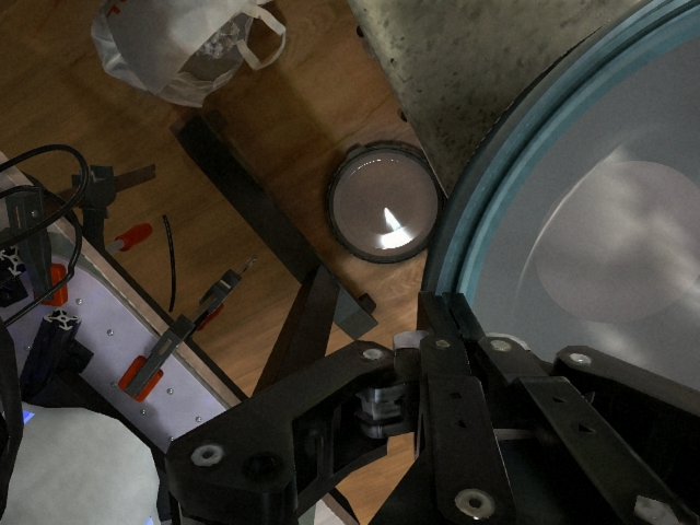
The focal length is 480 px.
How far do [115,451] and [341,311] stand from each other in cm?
81.6

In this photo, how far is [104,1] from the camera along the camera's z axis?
0.881 meters

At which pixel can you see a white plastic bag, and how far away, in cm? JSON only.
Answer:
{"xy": [176, 49], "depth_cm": 82.2}

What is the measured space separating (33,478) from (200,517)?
39.2 centimetres

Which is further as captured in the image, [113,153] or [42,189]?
[113,153]

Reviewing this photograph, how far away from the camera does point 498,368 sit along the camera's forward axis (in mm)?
112

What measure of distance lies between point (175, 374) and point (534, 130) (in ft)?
1.364

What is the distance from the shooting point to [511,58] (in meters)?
0.306

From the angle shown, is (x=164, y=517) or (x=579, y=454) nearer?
(x=579, y=454)

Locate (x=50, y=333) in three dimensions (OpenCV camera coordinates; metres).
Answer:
(-0.275, 0.065, 0.443)

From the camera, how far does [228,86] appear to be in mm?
1150

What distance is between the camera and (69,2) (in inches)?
44.06

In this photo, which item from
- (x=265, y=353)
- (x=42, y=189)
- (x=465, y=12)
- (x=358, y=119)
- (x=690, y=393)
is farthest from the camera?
(x=265, y=353)

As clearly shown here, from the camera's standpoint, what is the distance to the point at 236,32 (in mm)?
927

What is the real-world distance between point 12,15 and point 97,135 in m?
0.318

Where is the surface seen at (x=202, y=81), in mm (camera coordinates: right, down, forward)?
(-345, -425, 1129)

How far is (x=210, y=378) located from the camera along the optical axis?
482 mm

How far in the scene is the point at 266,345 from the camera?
4.458ft
